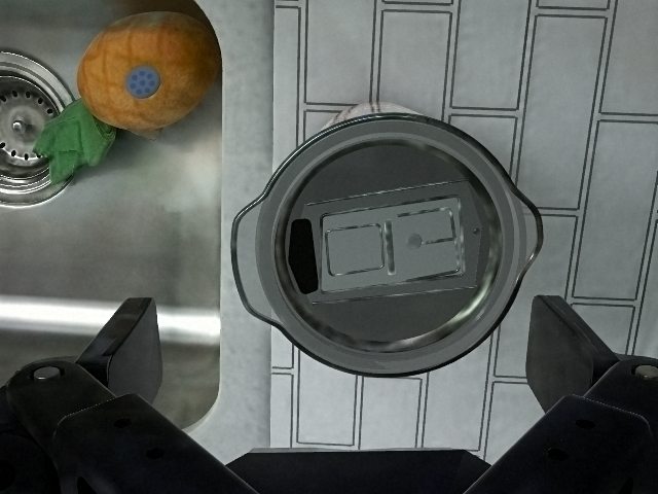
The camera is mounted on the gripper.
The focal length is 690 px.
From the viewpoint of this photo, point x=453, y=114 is 34.7 centimeters away.
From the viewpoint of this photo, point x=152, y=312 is 15.3 centimeters away.
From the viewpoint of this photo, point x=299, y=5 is 33.4 centimeters away.
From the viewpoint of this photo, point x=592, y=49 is 33.5 centimeters away.
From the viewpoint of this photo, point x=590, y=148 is 35.0 centimeters away.
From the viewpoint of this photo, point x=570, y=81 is 34.0 centimeters away.
